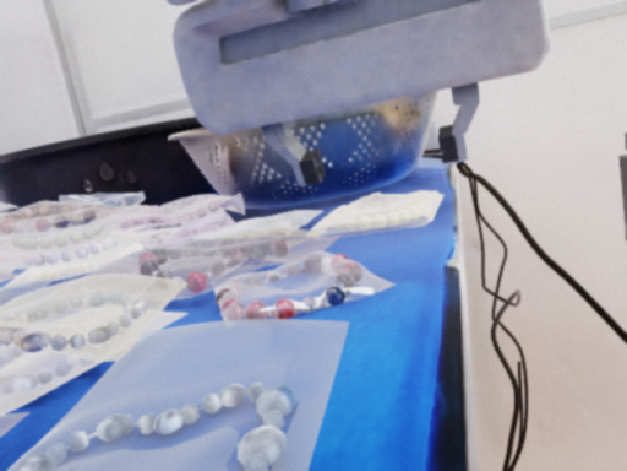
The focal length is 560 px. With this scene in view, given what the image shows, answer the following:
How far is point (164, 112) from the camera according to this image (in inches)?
35.19

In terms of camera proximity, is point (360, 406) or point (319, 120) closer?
point (360, 406)

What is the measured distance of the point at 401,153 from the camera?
1.585ft

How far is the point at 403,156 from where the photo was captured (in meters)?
0.487

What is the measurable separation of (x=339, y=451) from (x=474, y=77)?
0.760 feet

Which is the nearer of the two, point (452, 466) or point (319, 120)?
point (452, 466)

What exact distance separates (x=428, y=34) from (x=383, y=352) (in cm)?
19.1

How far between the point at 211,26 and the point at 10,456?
235 mm

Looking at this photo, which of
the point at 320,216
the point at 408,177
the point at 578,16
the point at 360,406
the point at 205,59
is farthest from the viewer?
the point at 578,16

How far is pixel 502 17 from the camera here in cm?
27.2

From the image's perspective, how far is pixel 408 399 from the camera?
0.414ft

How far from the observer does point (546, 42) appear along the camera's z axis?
10.78 inches

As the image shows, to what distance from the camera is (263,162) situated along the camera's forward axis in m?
0.460

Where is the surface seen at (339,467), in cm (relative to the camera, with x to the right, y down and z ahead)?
(0.5, 4.4, 10.6)

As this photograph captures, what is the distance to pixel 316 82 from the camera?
0.309m

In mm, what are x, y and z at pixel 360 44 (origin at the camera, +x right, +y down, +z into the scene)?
(25, -100, 294)

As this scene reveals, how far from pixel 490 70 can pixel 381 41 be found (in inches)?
2.28
